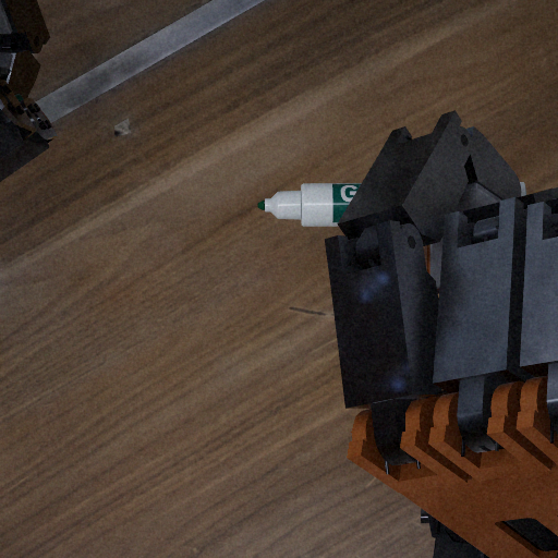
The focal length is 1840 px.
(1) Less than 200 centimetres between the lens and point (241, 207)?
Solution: yes
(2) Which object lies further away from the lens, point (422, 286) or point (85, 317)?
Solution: The farther one is point (85, 317).
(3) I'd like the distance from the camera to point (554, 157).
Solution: Estimated at 111.9 centimetres.
